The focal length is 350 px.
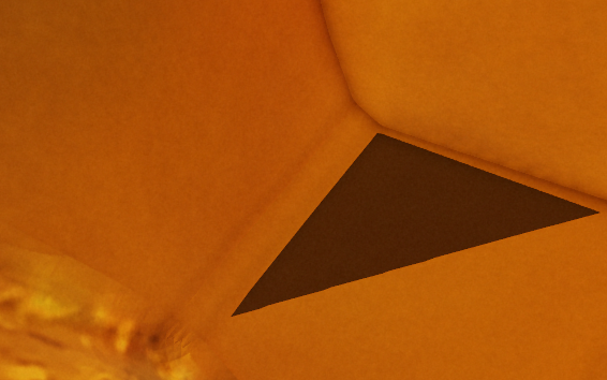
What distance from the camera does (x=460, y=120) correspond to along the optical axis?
0.912ft

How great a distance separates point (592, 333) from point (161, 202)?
0.255 meters

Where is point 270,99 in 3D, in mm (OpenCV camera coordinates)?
(-29, -63, 263)

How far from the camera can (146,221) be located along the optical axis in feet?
0.705

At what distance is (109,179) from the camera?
0.185 metres

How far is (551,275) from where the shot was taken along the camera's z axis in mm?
241

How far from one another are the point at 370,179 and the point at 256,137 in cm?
10.1

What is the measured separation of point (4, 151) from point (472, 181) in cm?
29.2

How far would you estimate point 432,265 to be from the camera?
0.258 meters

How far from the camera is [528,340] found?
22.4cm

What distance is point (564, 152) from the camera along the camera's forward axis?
25.1 cm

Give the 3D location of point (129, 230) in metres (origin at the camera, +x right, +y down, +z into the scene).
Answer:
(-0.116, 0.027, 0.207)

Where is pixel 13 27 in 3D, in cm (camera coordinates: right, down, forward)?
(-12.2, -6.8, 13.1)

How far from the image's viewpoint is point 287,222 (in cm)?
29.6

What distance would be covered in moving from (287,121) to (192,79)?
0.303 ft

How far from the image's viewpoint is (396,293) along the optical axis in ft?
0.826
